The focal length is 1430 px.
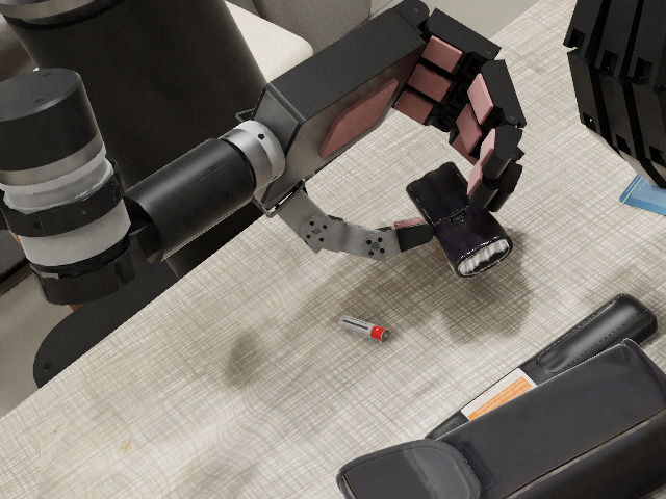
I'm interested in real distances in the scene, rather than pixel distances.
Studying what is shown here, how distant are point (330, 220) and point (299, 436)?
0.538ft

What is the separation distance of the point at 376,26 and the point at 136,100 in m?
0.26

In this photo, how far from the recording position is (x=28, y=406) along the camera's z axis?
47.32 inches

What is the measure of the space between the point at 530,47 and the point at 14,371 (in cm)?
135.7

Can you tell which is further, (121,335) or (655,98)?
(121,335)

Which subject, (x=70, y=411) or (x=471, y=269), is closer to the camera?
(x=471, y=269)

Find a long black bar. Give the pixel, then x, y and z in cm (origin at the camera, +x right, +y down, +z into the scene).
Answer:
[618,309], at (20.3, 4.3, 102.0)

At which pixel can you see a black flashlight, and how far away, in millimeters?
(464, 255), 1044 millimeters

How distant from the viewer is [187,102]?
1.21 metres

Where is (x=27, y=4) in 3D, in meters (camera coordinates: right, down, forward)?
(-0.238, -0.191, 1.118)

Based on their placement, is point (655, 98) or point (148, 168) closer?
point (655, 98)

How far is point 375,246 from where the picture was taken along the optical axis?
107.0cm

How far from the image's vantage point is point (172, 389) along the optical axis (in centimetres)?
115.6

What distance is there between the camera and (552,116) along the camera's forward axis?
120.9cm

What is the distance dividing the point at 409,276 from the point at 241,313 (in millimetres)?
146

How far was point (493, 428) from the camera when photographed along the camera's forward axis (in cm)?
92.8

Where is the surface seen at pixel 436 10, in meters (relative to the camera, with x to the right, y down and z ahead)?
(0.076, -0.175, 1.047)

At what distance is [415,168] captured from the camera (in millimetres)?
1226

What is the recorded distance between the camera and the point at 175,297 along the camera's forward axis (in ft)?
4.02
